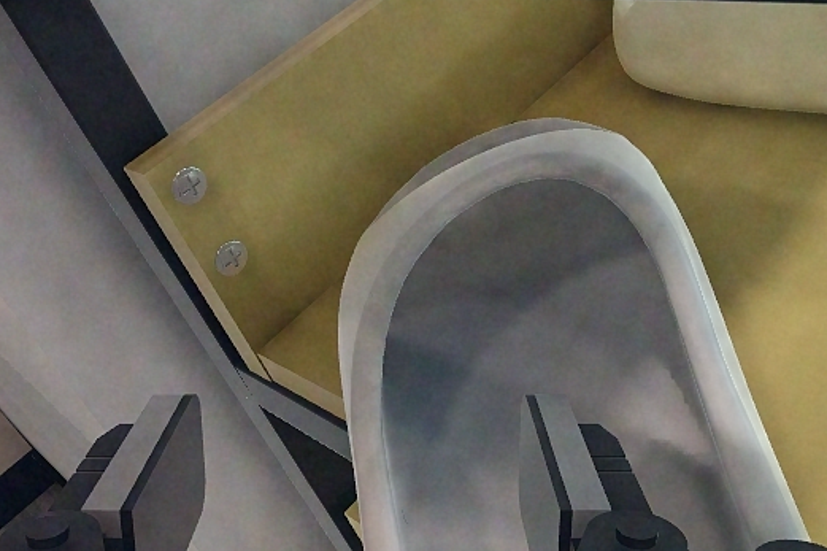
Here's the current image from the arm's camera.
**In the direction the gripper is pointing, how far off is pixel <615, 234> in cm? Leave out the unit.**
13.5

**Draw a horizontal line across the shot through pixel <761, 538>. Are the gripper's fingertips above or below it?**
above

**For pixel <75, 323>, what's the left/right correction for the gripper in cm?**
left by 11.6

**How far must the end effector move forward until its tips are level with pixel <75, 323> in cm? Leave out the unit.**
18.3

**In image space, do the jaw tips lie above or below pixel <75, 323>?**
below

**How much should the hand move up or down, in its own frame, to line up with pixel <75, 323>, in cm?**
down by 4.9

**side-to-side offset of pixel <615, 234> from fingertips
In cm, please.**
right by 7.1

